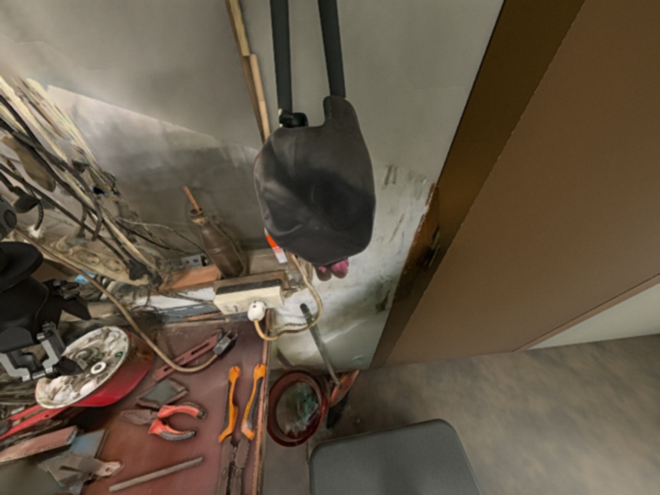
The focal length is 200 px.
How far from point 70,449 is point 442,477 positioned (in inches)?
40.48

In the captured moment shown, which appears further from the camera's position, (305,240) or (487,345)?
(487,345)

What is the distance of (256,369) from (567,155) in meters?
0.662

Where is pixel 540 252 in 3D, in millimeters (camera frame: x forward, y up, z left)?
(497, -12, -517)

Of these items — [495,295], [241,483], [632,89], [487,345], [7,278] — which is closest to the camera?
[7,278]

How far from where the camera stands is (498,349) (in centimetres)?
113.8

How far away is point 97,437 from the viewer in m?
0.366

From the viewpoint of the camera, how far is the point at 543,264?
0.539 meters

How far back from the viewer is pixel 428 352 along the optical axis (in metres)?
1.049

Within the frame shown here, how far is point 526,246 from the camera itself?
18.68 inches

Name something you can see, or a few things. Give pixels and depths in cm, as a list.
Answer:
- hanging dark cloth bag [309, 187]: 22.1 cm
- red can [119, 385]: 38.4 cm
- brown glass bottle [223, 259]: 42.4 cm

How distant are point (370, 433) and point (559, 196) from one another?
0.973m

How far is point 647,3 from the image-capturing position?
20.4 cm

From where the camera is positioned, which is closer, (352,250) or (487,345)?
(352,250)

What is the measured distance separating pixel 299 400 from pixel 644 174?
1233 mm

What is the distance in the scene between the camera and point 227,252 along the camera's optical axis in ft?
1.377

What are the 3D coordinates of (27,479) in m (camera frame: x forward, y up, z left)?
(0.334, -0.383, 0.500)

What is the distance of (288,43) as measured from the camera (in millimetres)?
167
